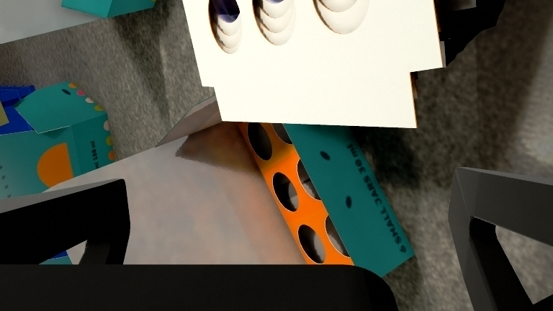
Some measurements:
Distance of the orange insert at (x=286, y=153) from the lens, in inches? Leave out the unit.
21.6
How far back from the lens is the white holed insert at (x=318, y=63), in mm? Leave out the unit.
299
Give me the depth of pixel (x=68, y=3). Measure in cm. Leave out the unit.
63.4
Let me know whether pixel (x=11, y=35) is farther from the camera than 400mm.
yes
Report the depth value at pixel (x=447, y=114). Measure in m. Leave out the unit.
0.415
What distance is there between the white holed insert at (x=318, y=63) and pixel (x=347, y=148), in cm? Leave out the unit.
20.1
